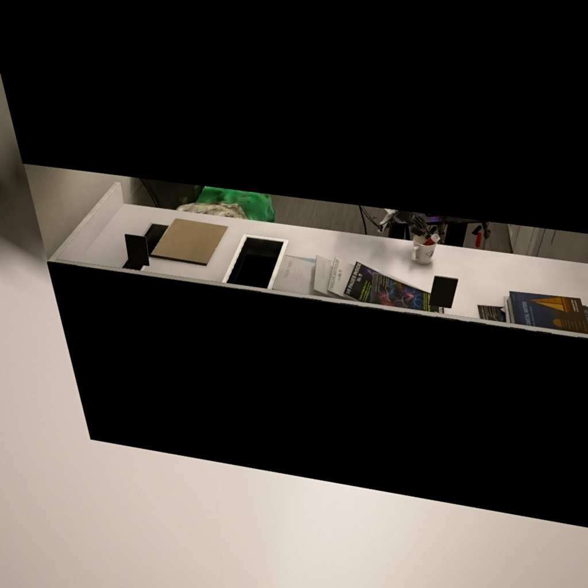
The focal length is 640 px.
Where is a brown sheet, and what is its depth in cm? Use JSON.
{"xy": [176, 245], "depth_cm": 250.2}
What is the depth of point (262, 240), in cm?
257.2
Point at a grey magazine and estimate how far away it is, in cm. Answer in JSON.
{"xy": [320, 277], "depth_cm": 220.5}
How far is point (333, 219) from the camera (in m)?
4.358
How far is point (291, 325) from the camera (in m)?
2.192
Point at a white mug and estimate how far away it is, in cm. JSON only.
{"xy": [417, 250], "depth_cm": 244.3}
